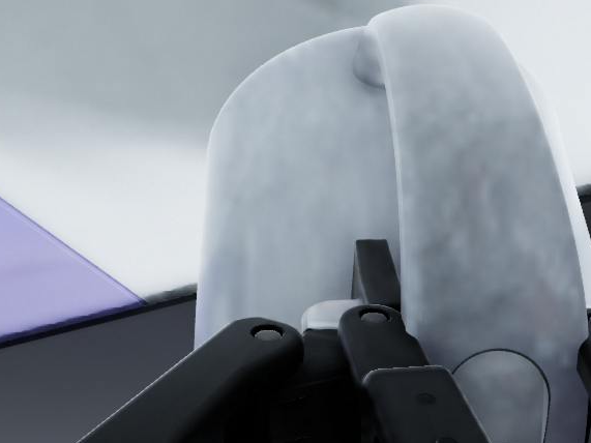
Operator: When you look at this picture and think about how far things are from the camera, which would you say is nearer, the surface at (33, 333) or the surface at (375, 379)?
(A) the surface at (33, 333)
(B) the surface at (375, 379)
Robot: (B) the surface at (375, 379)
Operator: Range to the surface at (453, 237)?
(A) 12.0 centimetres
(B) 21.5 centimetres
(C) 6.7 centimetres
(D) 3.7 centimetres
Robot: (A) 12.0 centimetres
Operator: Looking at this photo, what's the depth of the surface at (404, 433)?
(A) 8.8 centimetres
(B) 4.9 centimetres
(C) 2.7 centimetres
(D) 15.9 centimetres
Robot: (A) 8.8 centimetres
Operator: Work out how far the surface at (201, 48) is from the camera's viewpoint.
(A) 30.6 centimetres
(B) 52.5 centimetres
(C) 154.3 centimetres
(D) 90.0 centimetres
Robot: (A) 30.6 centimetres
